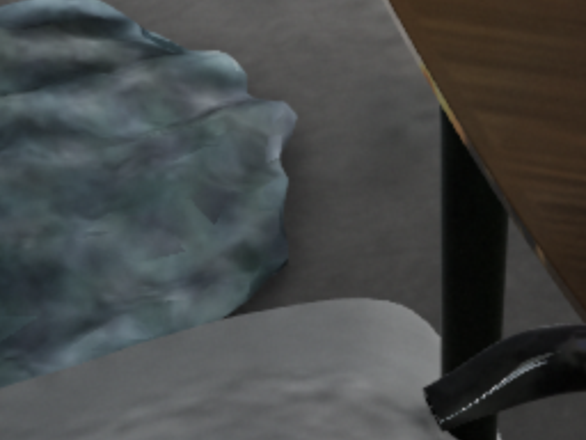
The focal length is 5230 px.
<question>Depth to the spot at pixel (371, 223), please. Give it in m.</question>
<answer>2.36 m</answer>
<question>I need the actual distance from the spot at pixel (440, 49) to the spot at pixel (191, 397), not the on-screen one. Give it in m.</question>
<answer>0.50 m</answer>
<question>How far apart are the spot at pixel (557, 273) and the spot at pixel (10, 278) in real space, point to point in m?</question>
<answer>0.88 m</answer>
